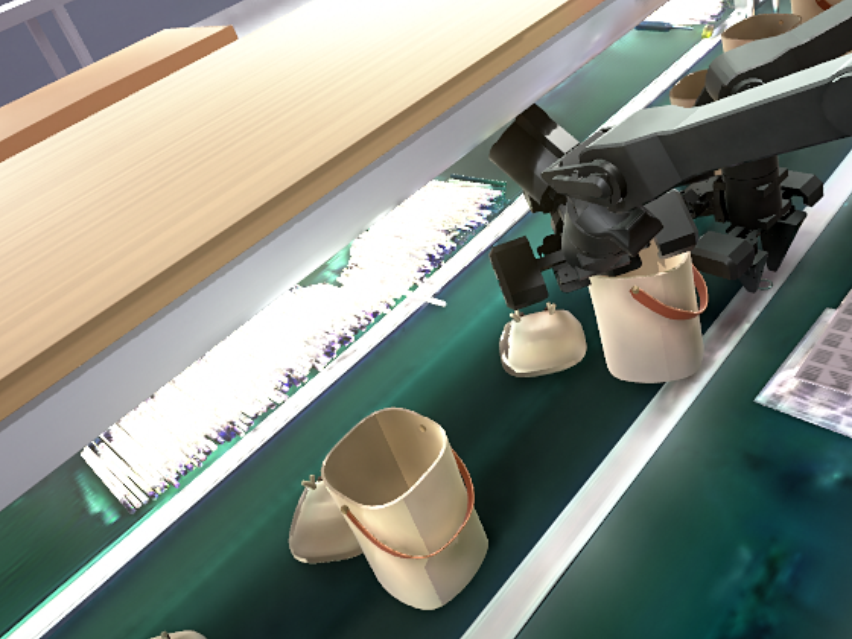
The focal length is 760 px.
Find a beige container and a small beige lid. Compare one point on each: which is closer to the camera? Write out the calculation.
Beige container: at (382, 463), depth ≈ 73.6 cm
Small beige lid: at (521, 356), depth ≈ 90.2 cm
Compare the depths: 73.6 < 90.2
Closer: beige container
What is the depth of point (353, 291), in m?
1.182
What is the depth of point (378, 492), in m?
0.740
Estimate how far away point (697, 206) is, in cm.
86.6
